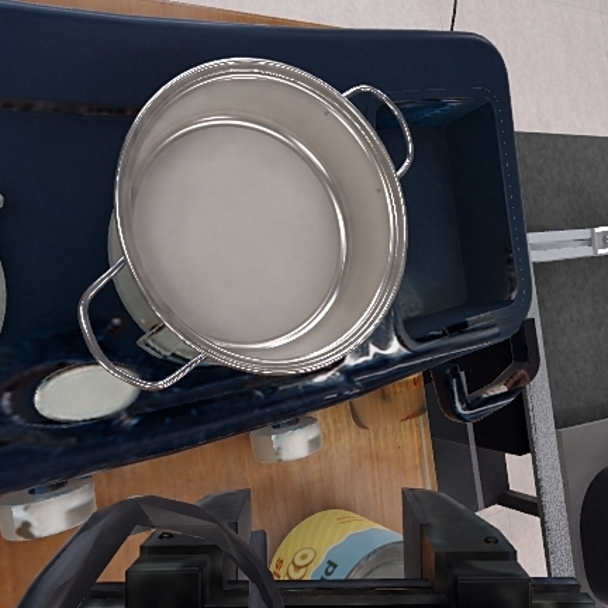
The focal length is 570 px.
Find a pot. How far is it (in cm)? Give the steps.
Position in the image: (230, 199)
Endpoints: (221, 364), (299, 69)
Span in pixels = sqrt((299 - 221)^2 + (364 - 69)^2) = 305 px
Actual span ≈ 10.0 cm
Depth = focal length * actual span / span in pixels = 570 * 10.0 / 305 = 18.7 cm
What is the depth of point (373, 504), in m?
0.287
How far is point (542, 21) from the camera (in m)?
1.436
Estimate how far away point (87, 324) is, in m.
0.152
